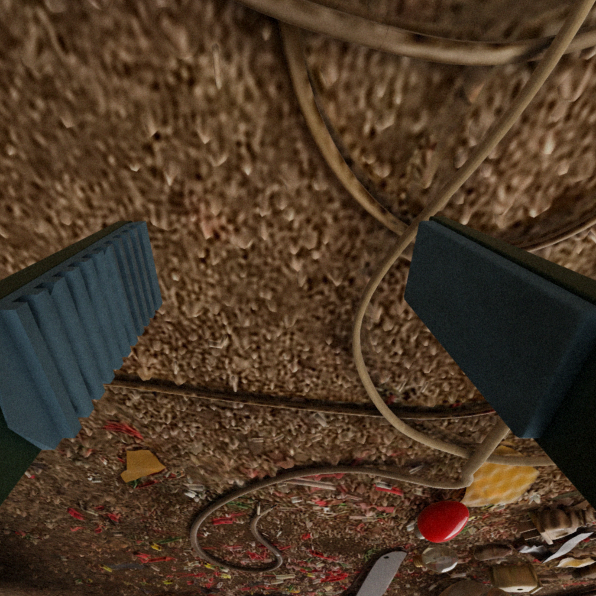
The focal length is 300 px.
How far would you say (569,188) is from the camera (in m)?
0.123

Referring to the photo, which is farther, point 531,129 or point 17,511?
point 17,511

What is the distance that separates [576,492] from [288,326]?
11.33 inches

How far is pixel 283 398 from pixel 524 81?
0.176 m

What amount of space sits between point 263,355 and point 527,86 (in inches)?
5.64

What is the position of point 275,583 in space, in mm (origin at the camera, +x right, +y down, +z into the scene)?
(-33, 361, 393)

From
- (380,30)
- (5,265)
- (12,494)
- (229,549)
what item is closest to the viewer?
(380,30)

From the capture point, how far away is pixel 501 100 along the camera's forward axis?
10.4 cm

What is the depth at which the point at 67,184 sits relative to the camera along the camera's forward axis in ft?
0.348

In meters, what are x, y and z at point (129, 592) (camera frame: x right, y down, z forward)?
(-0.246, 0.422, 0.424)

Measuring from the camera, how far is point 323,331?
0.516ft

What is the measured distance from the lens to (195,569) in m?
0.367

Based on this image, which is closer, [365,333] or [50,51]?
[50,51]

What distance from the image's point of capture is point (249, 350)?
16.3cm

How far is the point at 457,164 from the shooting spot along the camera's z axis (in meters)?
0.113

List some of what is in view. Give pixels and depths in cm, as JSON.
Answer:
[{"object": "knife", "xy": [375, 588], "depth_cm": 38.3}, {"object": "red candle bulb", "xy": [447, 515], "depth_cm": 24.8}]

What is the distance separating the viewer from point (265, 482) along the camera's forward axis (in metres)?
0.237

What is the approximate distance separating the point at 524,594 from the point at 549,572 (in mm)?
82
